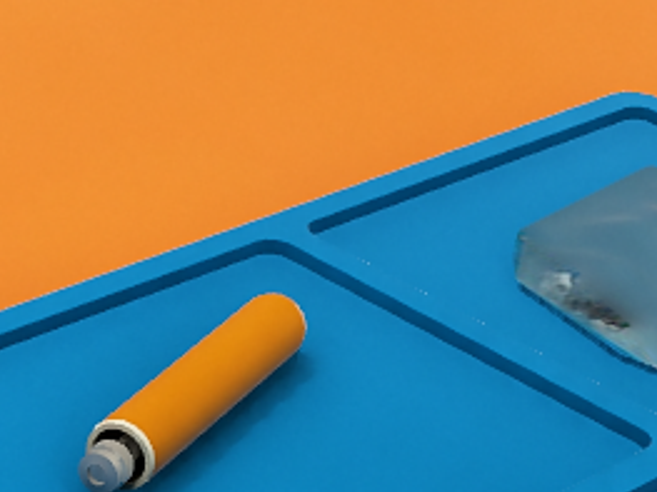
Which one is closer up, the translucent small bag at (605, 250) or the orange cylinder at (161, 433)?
The orange cylinder

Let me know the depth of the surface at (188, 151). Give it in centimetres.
42.7 cm

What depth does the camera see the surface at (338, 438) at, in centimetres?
35.5 cm

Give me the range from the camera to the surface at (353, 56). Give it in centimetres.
46.9 cm

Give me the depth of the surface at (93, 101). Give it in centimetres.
43.8 cm

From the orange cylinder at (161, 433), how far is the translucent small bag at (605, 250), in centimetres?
9.1 cm

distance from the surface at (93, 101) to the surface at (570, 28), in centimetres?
9.4 cm

